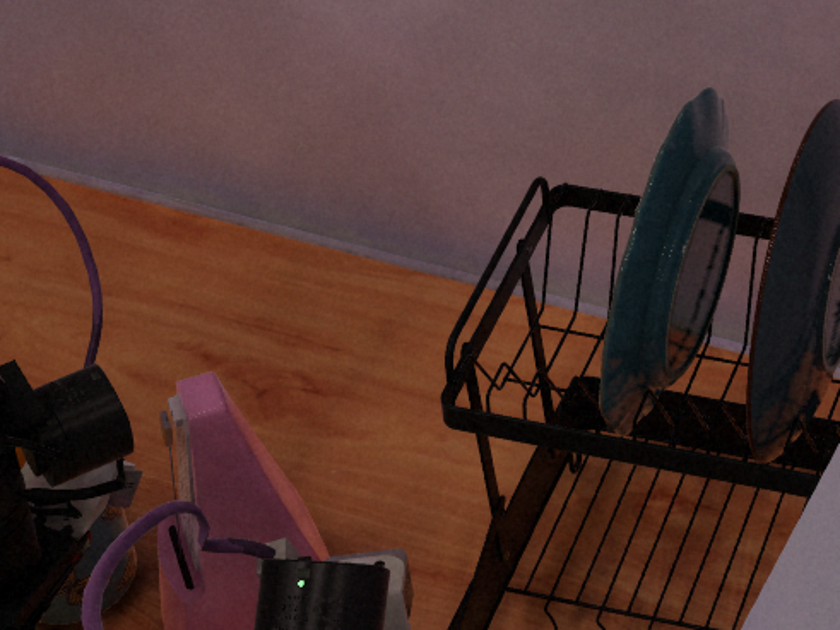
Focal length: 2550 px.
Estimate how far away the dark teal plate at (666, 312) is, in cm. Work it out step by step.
Real size: about 20.3 cm
Edges: (627, 434), (721, 97)
Apparent size = sqrt((721 - 627)^2 + (434 - 97)^2) = 350 px
Distance from the camera = focal length * real size / apparent size = 2550 * 20.3 / 350 = 147.9 cm
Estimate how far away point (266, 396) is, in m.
1.841
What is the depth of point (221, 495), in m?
1.581
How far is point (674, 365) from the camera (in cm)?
147.8
